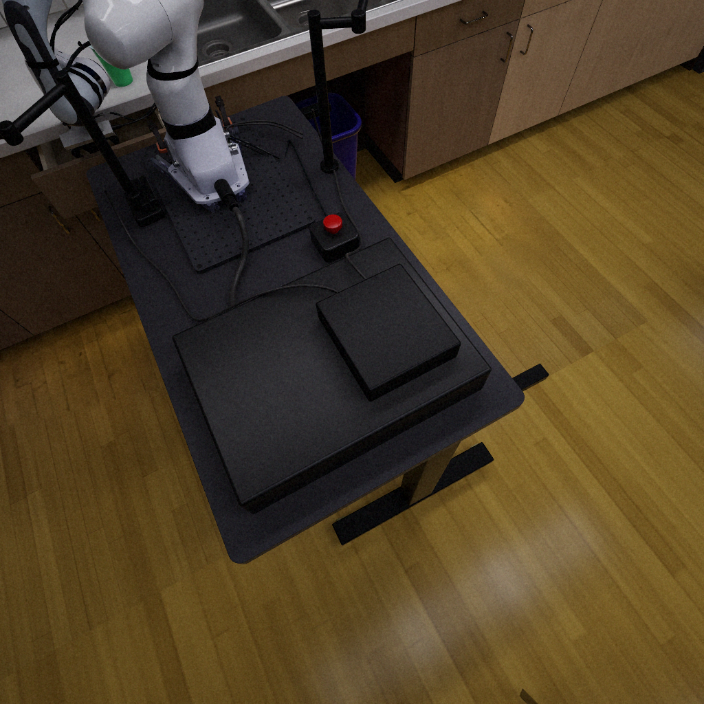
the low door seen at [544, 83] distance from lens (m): 2.18
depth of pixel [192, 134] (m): 1.03
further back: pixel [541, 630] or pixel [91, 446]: pixel [91, 446]
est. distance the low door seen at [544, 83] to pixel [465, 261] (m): 0.96
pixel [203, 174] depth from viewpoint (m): 1.05
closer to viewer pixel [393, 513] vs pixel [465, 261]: pixel [393, 513]
